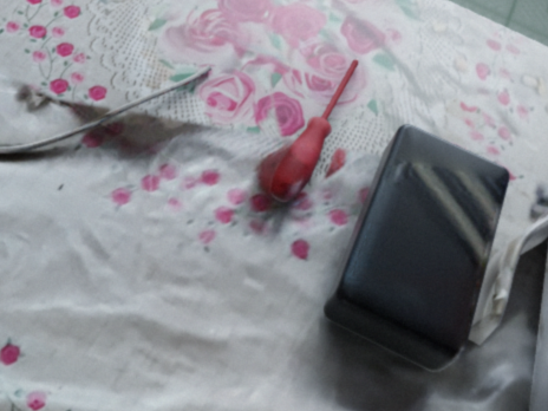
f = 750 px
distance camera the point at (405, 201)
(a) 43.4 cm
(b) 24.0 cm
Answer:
a
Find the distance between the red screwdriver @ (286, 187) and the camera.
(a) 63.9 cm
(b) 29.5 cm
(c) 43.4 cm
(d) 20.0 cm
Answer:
c
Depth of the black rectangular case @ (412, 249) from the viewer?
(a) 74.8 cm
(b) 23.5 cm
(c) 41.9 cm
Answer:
c
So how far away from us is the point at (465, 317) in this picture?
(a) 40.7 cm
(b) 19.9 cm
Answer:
a
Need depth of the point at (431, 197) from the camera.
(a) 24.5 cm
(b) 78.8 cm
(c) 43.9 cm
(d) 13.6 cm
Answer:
c
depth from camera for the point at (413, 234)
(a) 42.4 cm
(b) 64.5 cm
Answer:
a
